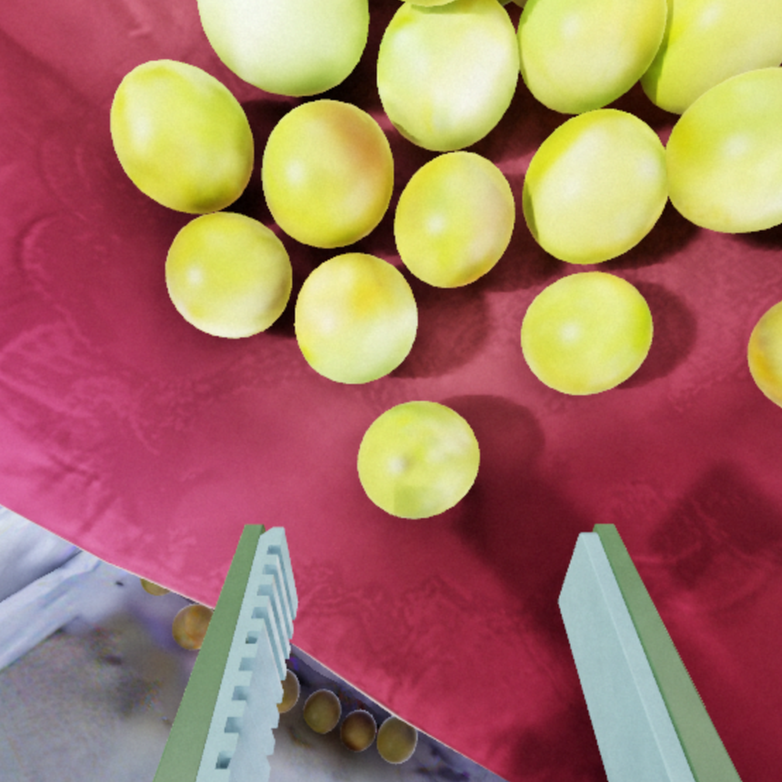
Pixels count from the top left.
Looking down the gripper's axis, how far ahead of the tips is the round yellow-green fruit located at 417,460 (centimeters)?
Around 2.8 centimeters.
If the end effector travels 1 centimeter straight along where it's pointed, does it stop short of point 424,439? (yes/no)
Yes.
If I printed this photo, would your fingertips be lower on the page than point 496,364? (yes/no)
Yes.
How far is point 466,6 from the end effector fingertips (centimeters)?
Around 12.3 centimeters.
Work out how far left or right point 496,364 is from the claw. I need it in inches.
Right: 1.0 inches.
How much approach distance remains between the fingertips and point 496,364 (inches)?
Around 2.8 inches.
